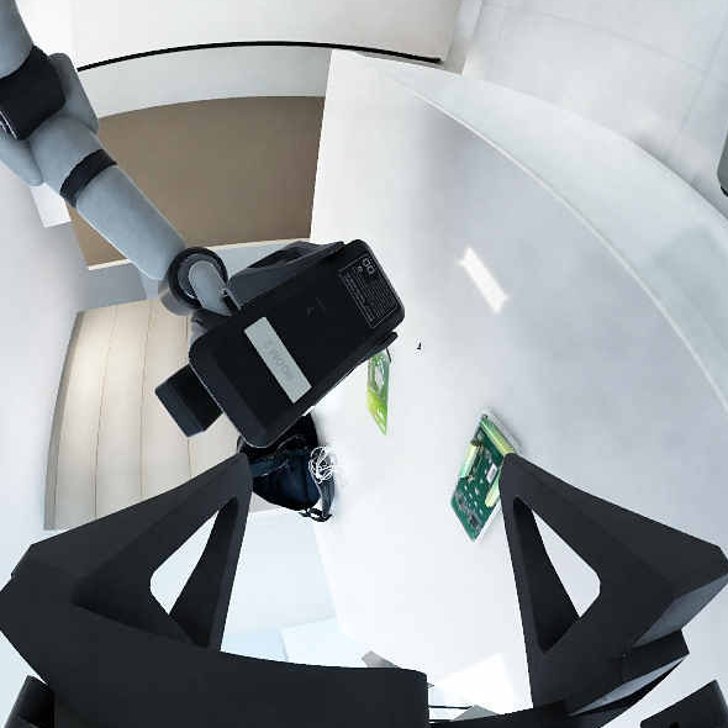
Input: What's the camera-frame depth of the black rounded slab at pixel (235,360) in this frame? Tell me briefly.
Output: 15.3 centimetres or so.
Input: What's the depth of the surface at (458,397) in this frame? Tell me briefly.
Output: 31.6 centimetres or so.
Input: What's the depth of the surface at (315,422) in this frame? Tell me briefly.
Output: 112.1 centimetres or so.
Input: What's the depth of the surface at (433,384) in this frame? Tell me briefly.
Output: 35.8 centimetres or so.
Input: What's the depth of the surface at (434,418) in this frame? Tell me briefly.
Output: 36.4 centimetres or so.
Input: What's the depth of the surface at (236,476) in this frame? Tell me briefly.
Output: 10.2 centimetres or so.
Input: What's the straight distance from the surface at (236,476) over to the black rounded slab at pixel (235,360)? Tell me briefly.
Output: About 6.4 centimetres.
